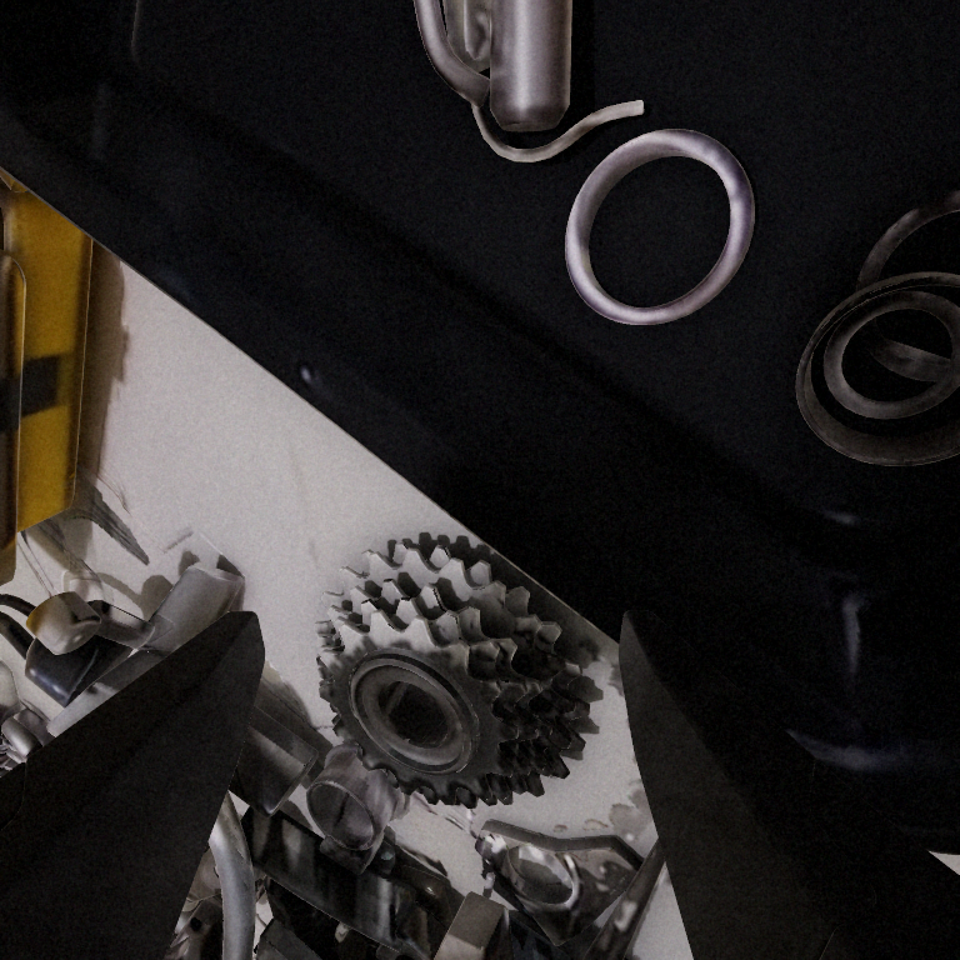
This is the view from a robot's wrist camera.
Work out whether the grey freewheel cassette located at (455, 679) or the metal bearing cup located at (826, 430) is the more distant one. The grey freewheel cassette is more distant.
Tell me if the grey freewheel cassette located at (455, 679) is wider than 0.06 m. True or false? true
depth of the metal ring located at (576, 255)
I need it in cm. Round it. The depth is 13 cm.
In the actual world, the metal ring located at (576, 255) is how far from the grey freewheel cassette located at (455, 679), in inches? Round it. ~4 in
